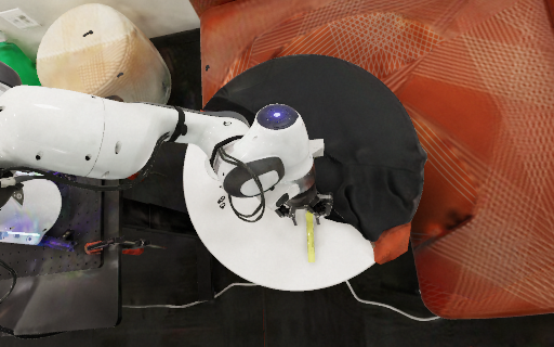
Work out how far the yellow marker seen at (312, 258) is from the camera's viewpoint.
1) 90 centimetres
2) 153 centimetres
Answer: 1)
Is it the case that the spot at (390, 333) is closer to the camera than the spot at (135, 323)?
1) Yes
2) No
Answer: 1)
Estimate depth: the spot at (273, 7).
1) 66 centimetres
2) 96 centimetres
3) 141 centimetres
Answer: 3)
